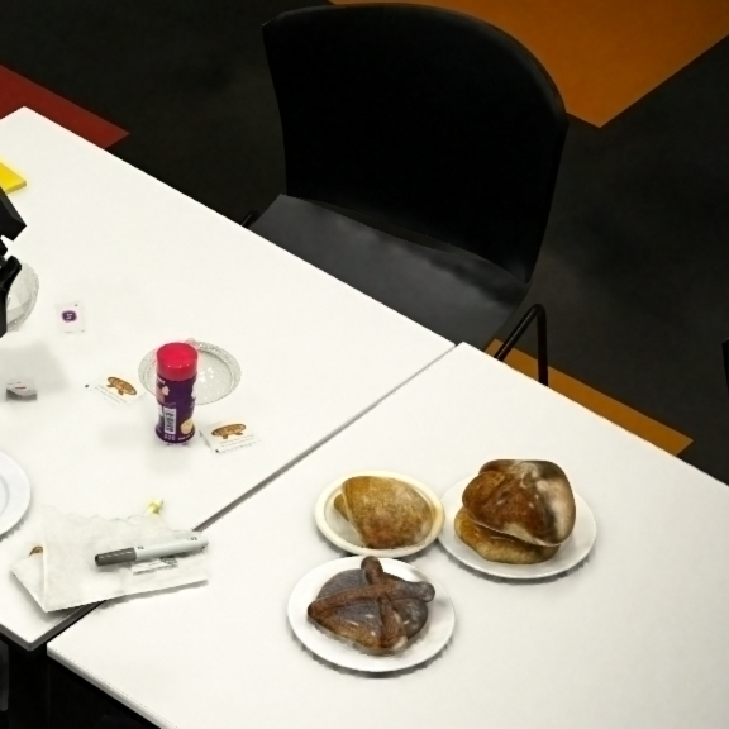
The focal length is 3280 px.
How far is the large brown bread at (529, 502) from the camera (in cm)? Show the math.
Actual size ≈ 12.7 cm
Opposite edges: (462, 502), (574, 502)
Apparent size = 574 − 462 = 112 px
Depth = focal length × actual size / apparent size = 3280 × 12.7 / 112 = 371.9 cm
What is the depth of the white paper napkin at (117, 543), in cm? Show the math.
Actual size ≈ 22.1 cm
Opposite edges: (8, 564), (191, 530)
Apparent size = √((191 − 8)² + (564 − 530)²) = 186 px
Depth = focal length × actual size / apparent size = 3280 × 22.1 / 186 = 389.7 cm
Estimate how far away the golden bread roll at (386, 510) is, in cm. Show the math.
Actual size ≈ 9.2 cm
Opposite edges: (348, 516), (427, 504)
Apparent size = √((427 − 348)² + (516 − 504)²) = 80 px
Depth = focal length × actual size / apparent size = 3280 × 9.2 / 80 = 377.2 cm
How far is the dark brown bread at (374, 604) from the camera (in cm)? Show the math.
Actual size ≈ 12.4 cm
Opposite edges: (326, 581), (422, 628)
Apparent size = √((422 − 326)² + (628 − 581)²) = 107 px
Depth = focal length × actual size / apparent size = 3280 × 12.4 / 107 = 380.1 cm
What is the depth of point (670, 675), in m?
3.603
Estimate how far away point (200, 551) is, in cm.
375.1
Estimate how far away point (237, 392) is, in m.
3.982
